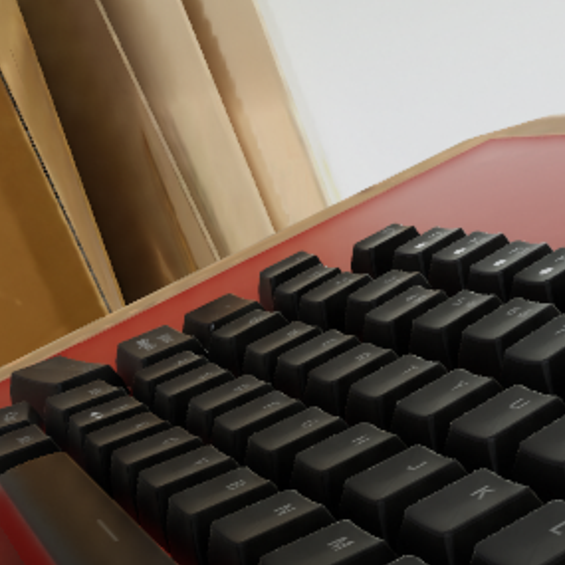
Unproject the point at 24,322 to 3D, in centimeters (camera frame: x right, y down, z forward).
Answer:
(-18.6, 2.8, 89.0)

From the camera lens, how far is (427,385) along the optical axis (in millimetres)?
203

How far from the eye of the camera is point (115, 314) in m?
0.400

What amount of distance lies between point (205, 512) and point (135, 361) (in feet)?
0.374

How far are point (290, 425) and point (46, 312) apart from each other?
0.699 metres

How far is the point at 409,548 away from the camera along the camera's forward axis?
0.162 metres

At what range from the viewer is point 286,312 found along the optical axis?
0.974ft

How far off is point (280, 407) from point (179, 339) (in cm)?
8.1

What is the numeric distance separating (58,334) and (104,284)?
53 millimetres

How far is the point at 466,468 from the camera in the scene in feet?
0.590

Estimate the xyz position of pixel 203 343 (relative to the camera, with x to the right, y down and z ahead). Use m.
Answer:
(-0.020, 0.015, 0.305)

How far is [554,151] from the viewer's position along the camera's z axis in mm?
375

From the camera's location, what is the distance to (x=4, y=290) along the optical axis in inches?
34.74

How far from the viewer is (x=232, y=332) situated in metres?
0.286

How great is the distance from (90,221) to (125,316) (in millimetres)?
448

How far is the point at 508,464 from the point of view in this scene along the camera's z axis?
0.566ft

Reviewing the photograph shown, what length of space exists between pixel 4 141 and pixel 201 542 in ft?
2.326

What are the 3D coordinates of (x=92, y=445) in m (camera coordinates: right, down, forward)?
(-0.038, 0.033, 0.246)
